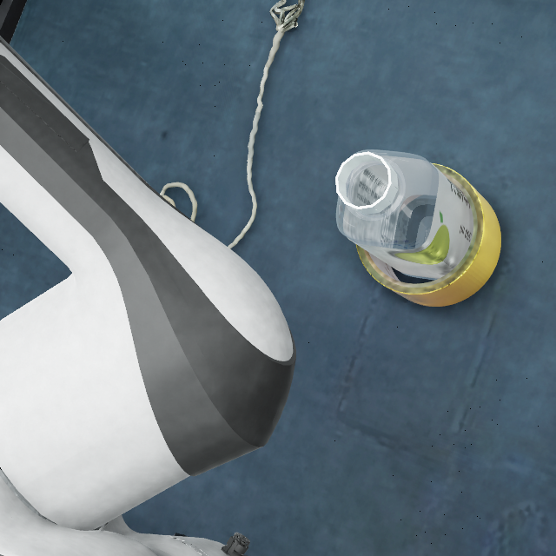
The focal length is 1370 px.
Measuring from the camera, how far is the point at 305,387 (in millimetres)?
990

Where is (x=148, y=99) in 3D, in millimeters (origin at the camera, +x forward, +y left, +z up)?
(1081, 102, 141)

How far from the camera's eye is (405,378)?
0.96 meters

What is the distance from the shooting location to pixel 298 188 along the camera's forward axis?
102.0 centimetres

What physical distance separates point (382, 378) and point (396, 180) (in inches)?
7.93

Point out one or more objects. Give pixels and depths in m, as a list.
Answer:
- rope (287, 24): 1.044 m
- tape roll (467, 274): 0.914 m

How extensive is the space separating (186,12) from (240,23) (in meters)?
0.05

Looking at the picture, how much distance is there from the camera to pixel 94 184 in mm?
513

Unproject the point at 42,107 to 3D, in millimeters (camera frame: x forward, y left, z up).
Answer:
(517, 89, 64)

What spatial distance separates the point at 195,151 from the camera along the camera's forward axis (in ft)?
3.47

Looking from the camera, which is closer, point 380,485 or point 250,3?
point 380,485

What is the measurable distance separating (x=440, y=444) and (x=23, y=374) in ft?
1.55

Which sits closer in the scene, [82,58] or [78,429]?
[78,429]

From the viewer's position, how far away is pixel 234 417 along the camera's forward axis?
1.715 feet

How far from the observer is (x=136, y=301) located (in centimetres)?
51.4

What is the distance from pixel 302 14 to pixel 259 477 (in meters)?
0.35

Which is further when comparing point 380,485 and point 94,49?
point 94,49

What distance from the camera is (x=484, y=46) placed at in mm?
986
